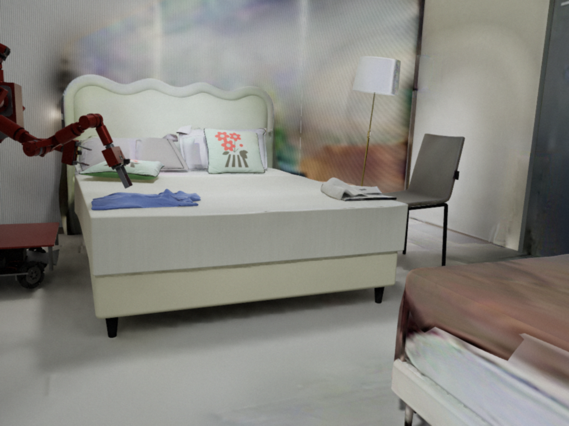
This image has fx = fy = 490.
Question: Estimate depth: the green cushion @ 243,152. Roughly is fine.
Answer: Roughly 3.7m.

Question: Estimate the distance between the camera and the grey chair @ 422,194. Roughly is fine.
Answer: The depth is 3.3m.

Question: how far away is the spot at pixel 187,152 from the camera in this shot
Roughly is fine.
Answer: It's 3.7m away.

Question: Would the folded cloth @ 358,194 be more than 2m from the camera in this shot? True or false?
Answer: True.

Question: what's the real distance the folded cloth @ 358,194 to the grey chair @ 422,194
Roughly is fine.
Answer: Roughly 1.0m in a straight line.

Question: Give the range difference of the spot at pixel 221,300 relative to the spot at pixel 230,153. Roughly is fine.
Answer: Just about -1.4m.

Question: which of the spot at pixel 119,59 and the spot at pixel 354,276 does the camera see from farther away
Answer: The spot at pixel 119,59 sits farther back.

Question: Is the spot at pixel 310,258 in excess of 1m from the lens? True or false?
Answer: True.

